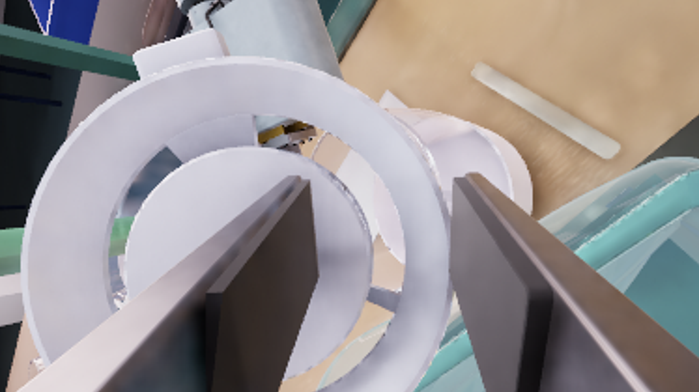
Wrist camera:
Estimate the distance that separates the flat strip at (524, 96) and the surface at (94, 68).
Around 83.9 centimeters.
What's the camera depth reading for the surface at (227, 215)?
It's 10.3 centimeters away.
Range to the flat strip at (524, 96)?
The depth is 33.5 centimeters.
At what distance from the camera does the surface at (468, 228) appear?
It's about 7.0 centimeters away.
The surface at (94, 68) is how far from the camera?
The surface at (94, 68) sits about 78.3 centimeters away.
